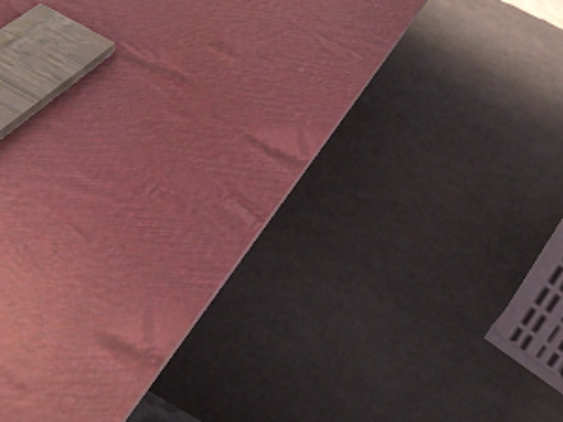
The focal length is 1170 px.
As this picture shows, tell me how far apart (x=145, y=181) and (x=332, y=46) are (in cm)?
38.0

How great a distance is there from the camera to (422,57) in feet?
7.059

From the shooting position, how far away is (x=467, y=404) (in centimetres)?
152.6

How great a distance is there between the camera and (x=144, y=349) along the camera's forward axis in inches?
36.61

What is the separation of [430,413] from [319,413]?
153 mm

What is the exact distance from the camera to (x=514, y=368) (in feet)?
5.269

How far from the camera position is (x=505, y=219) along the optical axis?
73.03 inches

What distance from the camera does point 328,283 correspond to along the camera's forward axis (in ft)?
5.285

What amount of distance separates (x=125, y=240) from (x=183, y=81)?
26.3 cm

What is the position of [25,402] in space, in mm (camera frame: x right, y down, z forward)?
(-189, 141, 854)

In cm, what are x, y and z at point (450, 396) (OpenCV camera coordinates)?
(21.6, 23.7, 152.7)

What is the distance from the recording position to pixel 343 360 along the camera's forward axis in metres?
1.511

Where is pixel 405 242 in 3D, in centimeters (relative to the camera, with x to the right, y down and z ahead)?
(18.1, 4.5, 173.3)

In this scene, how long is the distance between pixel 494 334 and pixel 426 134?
17.96 inches

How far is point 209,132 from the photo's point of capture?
1169mm

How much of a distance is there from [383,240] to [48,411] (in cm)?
92.7

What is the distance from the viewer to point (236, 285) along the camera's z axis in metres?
1.549
